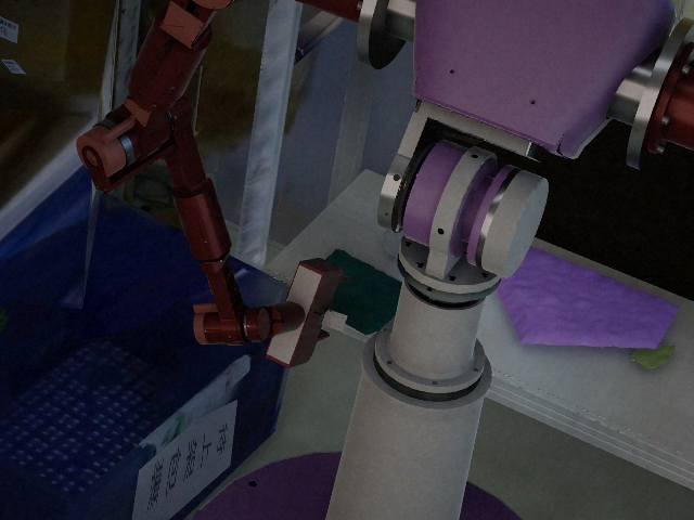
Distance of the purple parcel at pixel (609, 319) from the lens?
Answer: 298 centimeters
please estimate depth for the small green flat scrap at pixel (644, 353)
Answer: 294 centimeters
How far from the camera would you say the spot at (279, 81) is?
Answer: 277 centimeters
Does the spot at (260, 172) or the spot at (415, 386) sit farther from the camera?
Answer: the spot at (260, 172)
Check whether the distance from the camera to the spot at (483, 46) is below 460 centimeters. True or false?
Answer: true
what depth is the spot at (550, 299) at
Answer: 300 centimeters
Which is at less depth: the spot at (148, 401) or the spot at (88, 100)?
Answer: the spot at (88, 100)
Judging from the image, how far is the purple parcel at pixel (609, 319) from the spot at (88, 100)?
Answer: 94 centimeters
